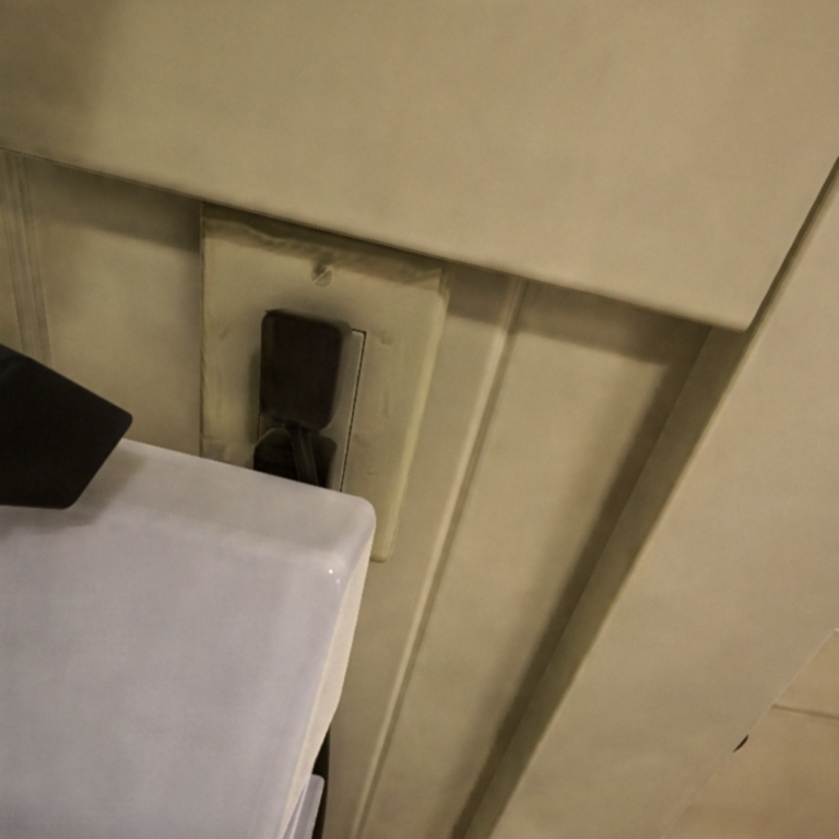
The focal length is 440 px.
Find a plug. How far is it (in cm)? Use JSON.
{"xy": [315, 349], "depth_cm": 12.5}
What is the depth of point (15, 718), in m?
0.11
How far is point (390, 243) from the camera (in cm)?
12.5
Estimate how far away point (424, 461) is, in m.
0.17
